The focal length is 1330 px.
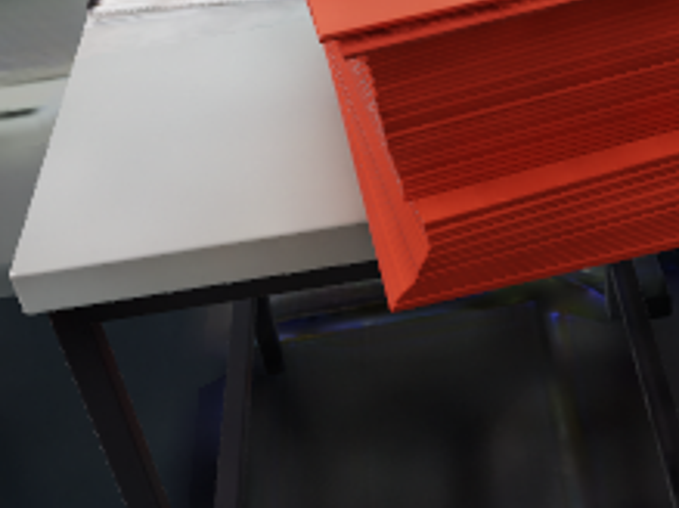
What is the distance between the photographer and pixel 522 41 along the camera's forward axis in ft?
2.310

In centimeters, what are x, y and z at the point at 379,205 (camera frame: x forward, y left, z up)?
(83.7, -2.7, 3.1)

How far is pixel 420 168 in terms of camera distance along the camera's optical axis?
2.433 feet

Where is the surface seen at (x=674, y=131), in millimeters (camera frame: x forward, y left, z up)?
(759, -195, 71)

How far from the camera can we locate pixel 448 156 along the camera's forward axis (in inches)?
29.10

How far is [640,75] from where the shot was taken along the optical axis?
0.729 metres

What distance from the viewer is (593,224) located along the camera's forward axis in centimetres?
76.2

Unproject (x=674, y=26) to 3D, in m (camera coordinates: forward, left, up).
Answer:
(0.714, -0.184, 0.125)

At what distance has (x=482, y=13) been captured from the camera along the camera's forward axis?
0.685 m

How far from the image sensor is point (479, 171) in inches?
29.53

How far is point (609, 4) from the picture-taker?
0.701m

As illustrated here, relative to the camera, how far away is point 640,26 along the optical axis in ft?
2.335
